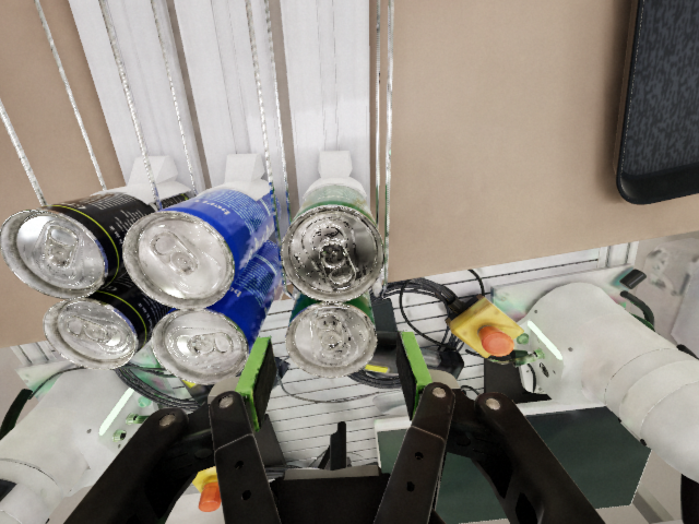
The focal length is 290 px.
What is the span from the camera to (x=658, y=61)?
23.6 centimetres

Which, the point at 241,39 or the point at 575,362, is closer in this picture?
the point at 241,39

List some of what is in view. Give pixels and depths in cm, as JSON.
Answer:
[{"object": "blue water can", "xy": [192, 231], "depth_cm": 14.1}, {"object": "black soda can", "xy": [37, 240], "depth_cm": 15.8}, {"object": "green soda can", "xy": [331, 347], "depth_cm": 16.8}]

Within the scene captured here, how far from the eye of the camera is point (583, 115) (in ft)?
0.831

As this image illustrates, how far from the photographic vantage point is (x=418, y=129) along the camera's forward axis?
25.4 cm

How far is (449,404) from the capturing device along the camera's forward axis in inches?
4.15

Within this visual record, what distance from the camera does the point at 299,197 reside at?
0.263 m

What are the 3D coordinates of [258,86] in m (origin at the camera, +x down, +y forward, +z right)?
(-0.101, 0.168, -0.052)

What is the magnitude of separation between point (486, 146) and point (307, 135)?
0.161 meters

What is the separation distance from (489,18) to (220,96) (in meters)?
0.221

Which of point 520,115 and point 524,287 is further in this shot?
point 524,287

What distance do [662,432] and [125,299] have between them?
0.500 meters

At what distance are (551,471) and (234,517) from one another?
0.088 meters

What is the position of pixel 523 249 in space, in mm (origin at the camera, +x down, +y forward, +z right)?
(-13, 300, 182)

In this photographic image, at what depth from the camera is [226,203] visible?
0.170m

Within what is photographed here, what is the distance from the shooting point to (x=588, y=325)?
39.9cm

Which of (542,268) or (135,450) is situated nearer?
(135,450)

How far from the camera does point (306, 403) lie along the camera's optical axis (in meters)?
0.559
